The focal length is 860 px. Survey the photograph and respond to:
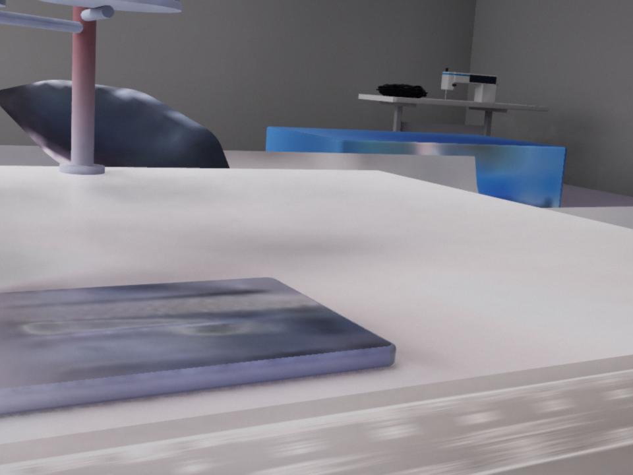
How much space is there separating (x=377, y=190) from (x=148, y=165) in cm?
26.4

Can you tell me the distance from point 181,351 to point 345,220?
28.0 cm

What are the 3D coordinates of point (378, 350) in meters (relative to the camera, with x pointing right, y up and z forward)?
(0.017, -0.032, 0.239)

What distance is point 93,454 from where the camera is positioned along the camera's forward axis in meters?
0.180

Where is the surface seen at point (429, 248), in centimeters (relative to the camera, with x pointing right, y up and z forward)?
(5.7, -0.5, 42.7)

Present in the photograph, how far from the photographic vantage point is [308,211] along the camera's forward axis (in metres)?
0.522

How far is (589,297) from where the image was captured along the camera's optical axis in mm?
343

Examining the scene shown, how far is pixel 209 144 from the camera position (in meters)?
0.848

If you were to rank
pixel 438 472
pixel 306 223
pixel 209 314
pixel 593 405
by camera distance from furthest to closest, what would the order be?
pixel 306 223 > pixel 209 314 > pixel 593 405 > pixel 438 472

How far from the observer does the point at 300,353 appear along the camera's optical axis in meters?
0.230

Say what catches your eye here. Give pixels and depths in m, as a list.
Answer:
- flat grey slab [49, 363]: 0.211 m

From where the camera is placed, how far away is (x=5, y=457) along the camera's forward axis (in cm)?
17.5

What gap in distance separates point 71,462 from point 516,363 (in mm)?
133

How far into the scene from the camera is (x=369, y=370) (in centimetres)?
23.9

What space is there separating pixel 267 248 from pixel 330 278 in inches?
2.43

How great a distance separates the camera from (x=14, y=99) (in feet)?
2.553

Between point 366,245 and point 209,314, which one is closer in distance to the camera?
point 209,314
